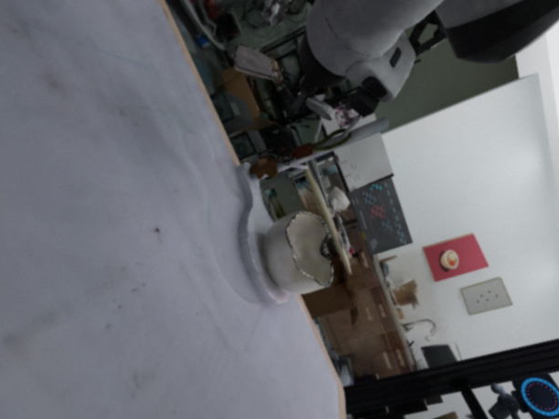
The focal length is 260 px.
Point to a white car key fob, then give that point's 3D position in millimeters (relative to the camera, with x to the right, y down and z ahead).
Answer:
(246, 58), at (-47, -244, 428)

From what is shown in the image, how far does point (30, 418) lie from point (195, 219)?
0.191m

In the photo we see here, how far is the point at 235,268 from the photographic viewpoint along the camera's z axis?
0.340 m

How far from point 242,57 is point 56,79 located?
285mm

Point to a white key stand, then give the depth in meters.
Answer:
[247,226], 0.380 meters

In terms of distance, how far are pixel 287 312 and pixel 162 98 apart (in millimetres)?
365

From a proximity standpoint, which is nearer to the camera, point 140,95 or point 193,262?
point 193,262

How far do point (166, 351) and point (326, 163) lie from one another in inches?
65.50

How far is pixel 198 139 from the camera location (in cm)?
37.4

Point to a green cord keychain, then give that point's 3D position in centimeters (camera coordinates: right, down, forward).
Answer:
(266, 167), at (-1.8, -7.2, 44.8)

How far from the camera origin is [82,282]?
17.0 cm

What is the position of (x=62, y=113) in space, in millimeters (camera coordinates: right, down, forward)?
(-150, -68, 201)

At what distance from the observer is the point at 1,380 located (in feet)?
0.413

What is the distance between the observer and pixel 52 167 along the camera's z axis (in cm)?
18.1

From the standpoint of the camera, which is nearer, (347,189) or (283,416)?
(283,416)

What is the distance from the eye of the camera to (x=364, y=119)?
1.610m

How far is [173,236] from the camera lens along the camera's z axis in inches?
10.11

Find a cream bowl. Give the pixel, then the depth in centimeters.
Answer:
(283, 252), 35.8 centimeters

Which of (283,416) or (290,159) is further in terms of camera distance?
(290,159)

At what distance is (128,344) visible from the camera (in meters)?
0.181

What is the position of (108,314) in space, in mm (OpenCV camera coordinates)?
(-106, 67, 177)
